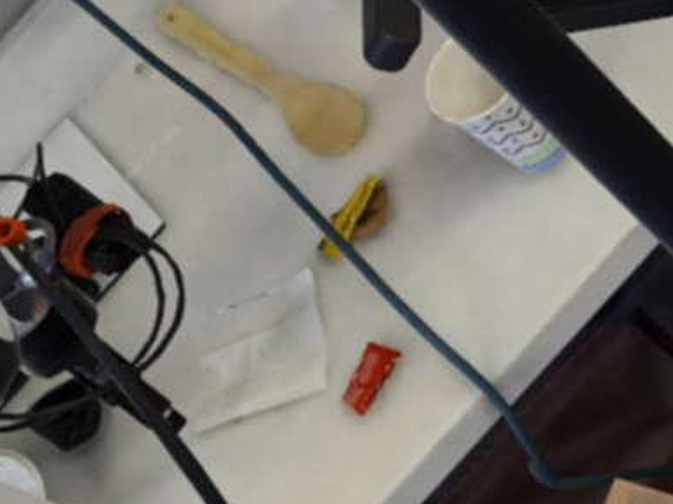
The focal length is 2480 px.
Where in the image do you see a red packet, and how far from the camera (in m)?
[374, 355], 1.960 m

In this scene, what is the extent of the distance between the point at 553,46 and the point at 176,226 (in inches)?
46.29

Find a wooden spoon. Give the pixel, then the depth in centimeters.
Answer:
(334, 132), 210.8 centimeters

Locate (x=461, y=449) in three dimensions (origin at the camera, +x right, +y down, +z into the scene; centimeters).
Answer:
(9.7, 15.3, 192.3)

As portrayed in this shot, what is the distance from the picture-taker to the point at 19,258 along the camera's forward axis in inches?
53.54

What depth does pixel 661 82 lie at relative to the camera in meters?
1.937

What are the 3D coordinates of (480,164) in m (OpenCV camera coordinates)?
(0.117, -0.071, 2.004)

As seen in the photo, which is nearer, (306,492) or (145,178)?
(306,492)

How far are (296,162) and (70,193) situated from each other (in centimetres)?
28.2

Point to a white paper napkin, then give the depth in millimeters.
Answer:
(242, 358), 2053 millimeters

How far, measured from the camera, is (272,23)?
2.217 metres

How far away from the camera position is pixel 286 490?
1.965 m

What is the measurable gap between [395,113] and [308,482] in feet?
1.089

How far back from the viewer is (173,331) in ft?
5.728

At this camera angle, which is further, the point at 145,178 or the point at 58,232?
the point at 145,178

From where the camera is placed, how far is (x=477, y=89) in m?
1.956

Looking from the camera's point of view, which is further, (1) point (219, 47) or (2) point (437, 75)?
(1) point (219, 47)

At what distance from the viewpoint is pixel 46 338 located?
6.071 ft

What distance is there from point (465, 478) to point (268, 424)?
16.6 centimetres

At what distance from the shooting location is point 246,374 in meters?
2.041
